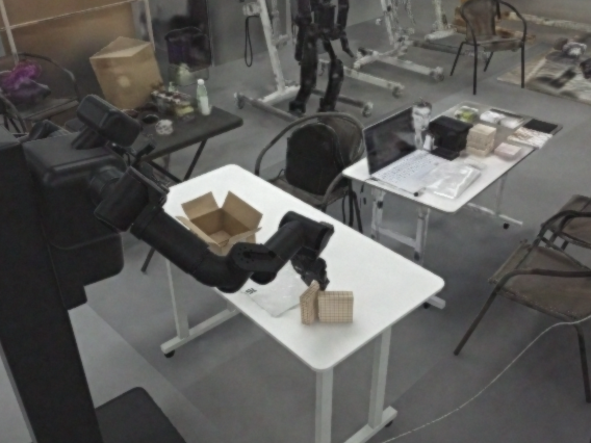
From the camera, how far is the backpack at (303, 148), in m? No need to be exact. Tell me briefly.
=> Measured from the camera, the backpack at (303, 148) is 3.2 m away.
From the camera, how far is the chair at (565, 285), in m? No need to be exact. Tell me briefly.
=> Measured from the camera, the chair at (565, 285) is 2.6 m away.
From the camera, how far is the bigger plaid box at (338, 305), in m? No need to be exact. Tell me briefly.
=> Measured from the camera, the bigger plaid box at (338, 305) is 1.8 m away.
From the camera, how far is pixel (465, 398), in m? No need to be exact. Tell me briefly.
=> Measured from the camera, pixel (465, 398) is 2.6 m away.
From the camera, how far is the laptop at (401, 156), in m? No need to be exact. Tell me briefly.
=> Measured from the camera, the laptop at (401, 156) is 3.0 m away.
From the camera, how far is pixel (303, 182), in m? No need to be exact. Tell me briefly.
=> Measured from the camera, pixel (303, 182) is 3.2 m away.
